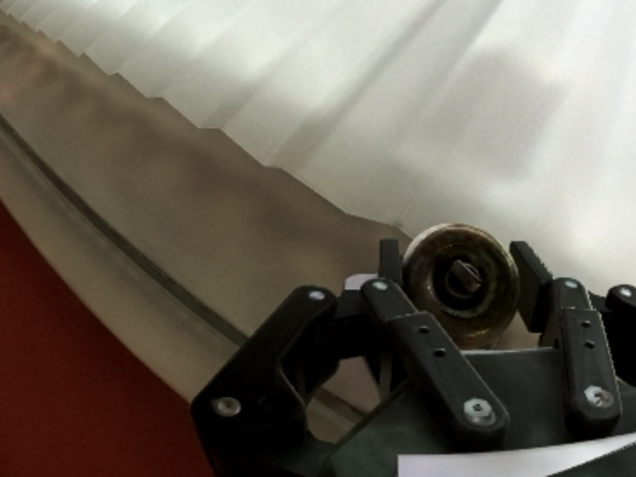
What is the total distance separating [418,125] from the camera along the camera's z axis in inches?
8.64

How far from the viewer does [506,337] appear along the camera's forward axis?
0.186 metres

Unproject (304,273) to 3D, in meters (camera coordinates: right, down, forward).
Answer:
(-0.007, 0.018, 0.211)

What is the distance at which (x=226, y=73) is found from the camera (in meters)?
0.244

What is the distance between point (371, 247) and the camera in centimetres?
21.2

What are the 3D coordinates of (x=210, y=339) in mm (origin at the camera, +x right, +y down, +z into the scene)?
(-59, 54, 218)

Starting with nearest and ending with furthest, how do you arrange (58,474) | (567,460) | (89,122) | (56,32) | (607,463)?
(607,463) < (567,460) < (58,474) < (89,122) < (56,32)

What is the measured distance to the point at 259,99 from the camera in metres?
0.224

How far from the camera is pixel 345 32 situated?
0.244 metres

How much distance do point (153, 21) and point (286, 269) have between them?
225mm

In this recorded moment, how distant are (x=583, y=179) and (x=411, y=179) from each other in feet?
0.328

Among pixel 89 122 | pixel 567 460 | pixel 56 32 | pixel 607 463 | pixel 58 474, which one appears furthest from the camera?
pixel 56 32

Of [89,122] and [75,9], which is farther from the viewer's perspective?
[75,9]

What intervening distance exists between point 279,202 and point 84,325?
0.162 meters

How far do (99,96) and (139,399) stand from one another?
218mm

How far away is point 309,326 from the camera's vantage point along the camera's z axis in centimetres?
10.6

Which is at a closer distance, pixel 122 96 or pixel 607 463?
pixel 607 463

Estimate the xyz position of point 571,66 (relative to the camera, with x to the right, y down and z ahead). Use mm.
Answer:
(163, -113, 220)

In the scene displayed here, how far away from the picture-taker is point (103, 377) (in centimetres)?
23.7

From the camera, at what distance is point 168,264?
0.223 metres

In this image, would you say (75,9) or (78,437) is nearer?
(78,437)

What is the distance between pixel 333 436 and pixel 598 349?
0.486 feet
